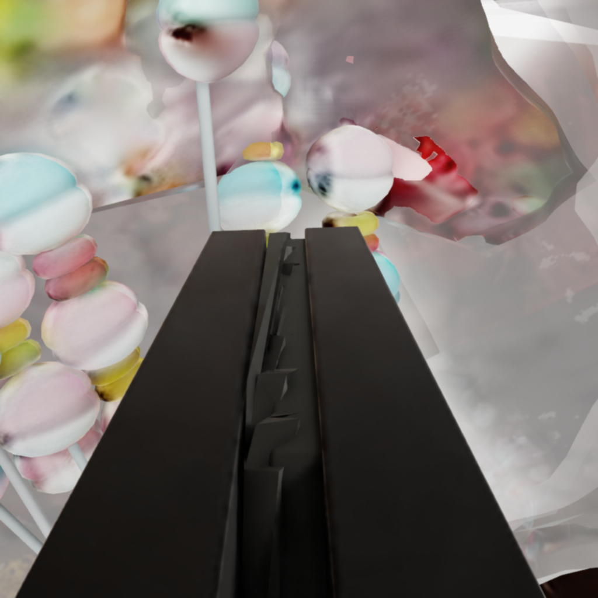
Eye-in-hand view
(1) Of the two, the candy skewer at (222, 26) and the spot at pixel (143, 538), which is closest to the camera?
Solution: The spot at pixel (143, 538).
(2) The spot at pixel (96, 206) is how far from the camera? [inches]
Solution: Roughly 7.9 in.
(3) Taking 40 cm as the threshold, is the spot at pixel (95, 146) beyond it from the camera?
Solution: Nope.
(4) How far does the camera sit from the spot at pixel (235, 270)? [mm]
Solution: Roughly 63 mm.
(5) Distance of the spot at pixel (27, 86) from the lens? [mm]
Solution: Roughly 176 mm.
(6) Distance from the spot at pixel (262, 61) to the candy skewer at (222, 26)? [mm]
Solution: Roughly 26 mm.
